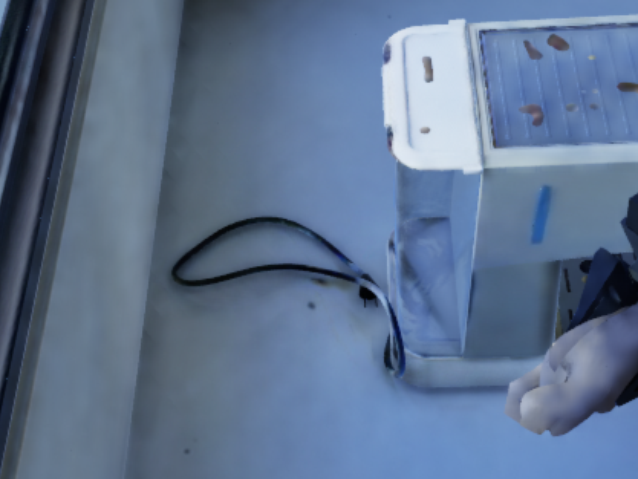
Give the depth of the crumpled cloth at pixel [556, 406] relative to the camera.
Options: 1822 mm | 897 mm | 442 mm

897 mm

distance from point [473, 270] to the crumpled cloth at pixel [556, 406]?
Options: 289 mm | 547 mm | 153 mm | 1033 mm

289 mm

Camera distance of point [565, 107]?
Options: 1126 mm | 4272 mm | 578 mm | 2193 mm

1126 mm

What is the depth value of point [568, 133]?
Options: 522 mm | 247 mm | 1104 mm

1104 mm

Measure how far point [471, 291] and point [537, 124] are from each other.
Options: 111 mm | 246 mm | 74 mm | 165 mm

165 mm

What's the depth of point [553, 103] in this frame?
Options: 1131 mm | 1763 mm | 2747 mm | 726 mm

1131 mm

